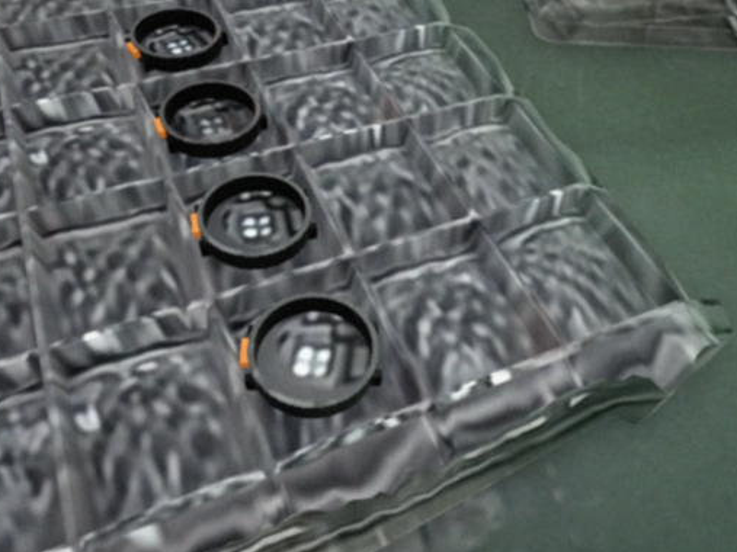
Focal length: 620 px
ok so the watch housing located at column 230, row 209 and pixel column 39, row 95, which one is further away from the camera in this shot pixel column 39, row 95
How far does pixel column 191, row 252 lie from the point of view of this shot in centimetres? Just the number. 24.6
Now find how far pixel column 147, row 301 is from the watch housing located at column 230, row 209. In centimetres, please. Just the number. 5.4
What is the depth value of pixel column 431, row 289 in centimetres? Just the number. 25.5
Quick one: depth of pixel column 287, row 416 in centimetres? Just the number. 21.9
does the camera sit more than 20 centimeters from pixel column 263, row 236 yes
